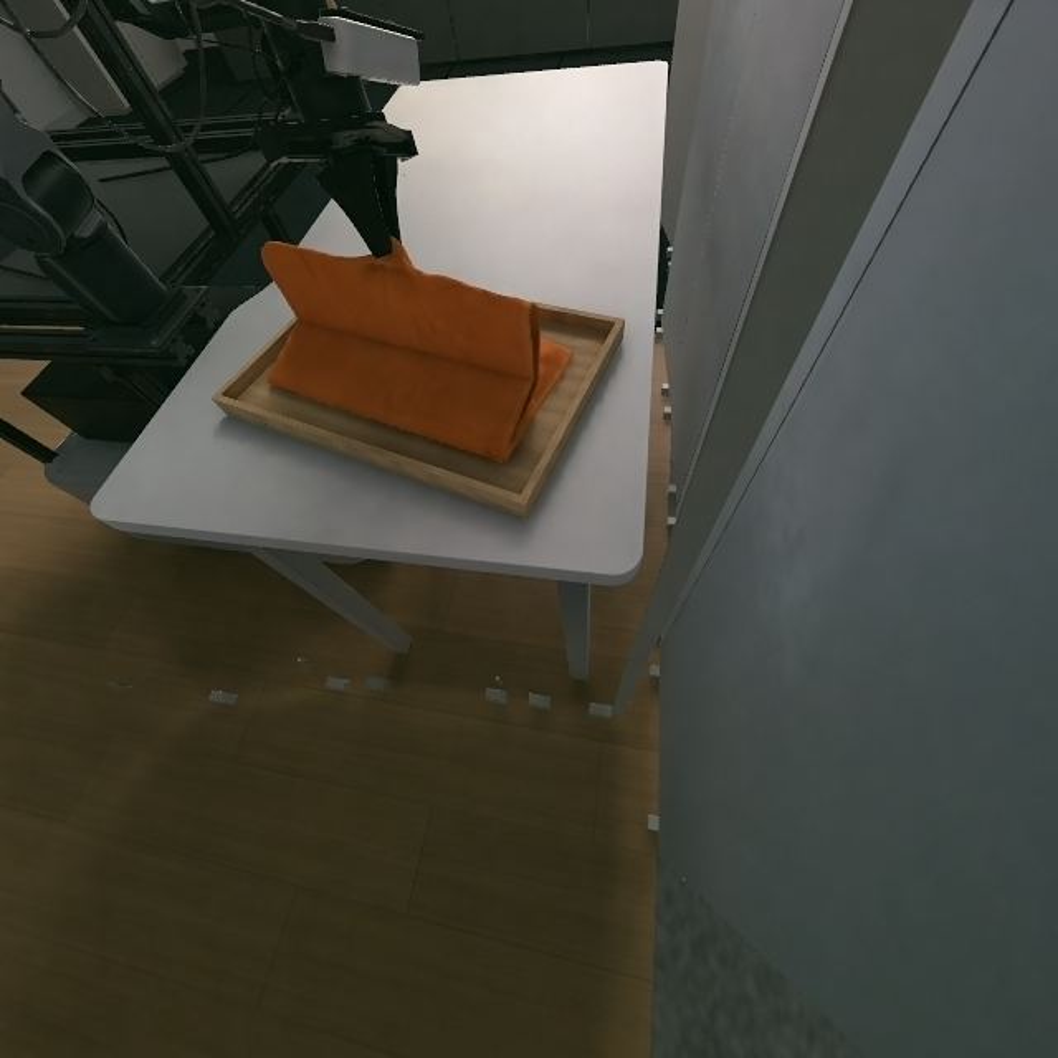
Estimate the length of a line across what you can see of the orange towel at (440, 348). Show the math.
Actual size ≈ 33.5 cm
Edge pixels: (282, 294), (553, 387)
Size in pixels = sqrt((553 - 282)^2 + (387 - 294)^2) = 287 px
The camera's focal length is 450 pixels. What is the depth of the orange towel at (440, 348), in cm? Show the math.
Distance = focal length * actual size / size in pixels = 450 * 33.5 / 287 = 52.5 cm
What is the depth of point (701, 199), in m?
1.044
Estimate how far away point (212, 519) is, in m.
0.469
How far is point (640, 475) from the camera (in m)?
0.438
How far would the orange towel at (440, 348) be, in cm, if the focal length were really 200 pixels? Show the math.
Distance = focal length * actual size / size in pixels = 200 * 33.5 / 287 = 23.3 cm
